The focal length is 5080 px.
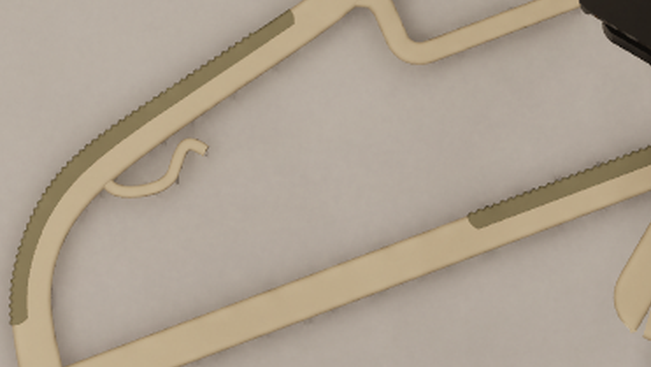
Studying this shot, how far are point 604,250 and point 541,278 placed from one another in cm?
2.0

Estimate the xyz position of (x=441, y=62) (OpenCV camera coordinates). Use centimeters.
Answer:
(3.4, -3.5, 147.7)

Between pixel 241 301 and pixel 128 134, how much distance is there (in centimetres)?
5.8

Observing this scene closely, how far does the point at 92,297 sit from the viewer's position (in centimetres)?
147.6

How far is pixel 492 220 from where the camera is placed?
1.467 metres

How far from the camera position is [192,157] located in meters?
1.478

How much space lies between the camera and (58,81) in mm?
1481

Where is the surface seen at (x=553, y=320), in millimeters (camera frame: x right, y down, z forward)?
(66, 40, 1469)

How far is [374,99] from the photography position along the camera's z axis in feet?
4.845

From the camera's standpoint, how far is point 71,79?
4.860 ft

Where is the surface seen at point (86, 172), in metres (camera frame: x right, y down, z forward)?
(-0.069, -0.003, 1.474)

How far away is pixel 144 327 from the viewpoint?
1474 mm

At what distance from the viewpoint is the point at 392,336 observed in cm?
147.1

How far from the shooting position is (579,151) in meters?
1.473
